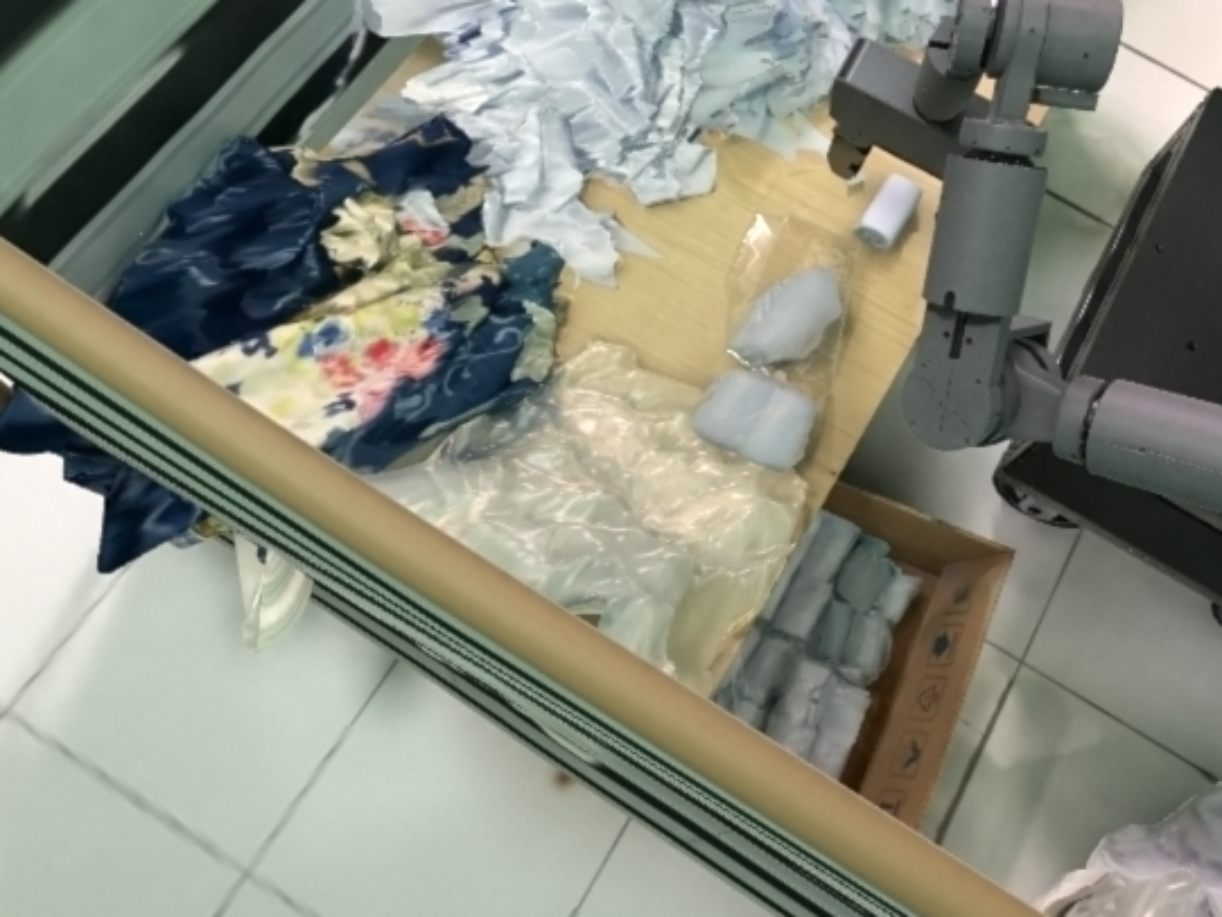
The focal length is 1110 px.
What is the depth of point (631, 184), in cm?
125.9
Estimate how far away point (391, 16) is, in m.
1.237
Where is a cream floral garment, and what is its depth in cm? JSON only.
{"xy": [310, 378], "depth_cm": 107.9}
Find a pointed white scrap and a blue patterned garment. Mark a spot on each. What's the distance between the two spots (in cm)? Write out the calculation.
Pointed white scrap: at (586, 247), depth ≈ 121.9 cm
Blue patterned garment: at (489, 367), depth ≈ 112.9 cm
Gap in the image plane ≈ 15.8 cm
Depth gap = 121.9 - 112.9 = 9.0 cm
Total distance = √(gap in the image plane² + depth gap²) = √(15.8² + 9.0²) = 18.2 cm
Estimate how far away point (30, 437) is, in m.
1.069
